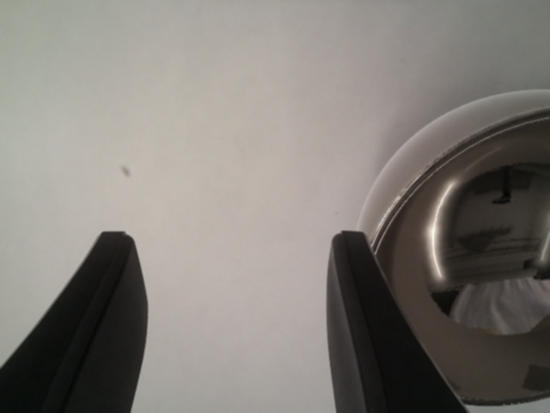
the surface at x=208, y=286 camera distance = 26.7 centimetres
camera range to the surface at x=385, y=370 = 8.1 centimetres
Euclidean the surface at x=106, y=182–the surface at x=137, y=406 = 12.4 centimetres
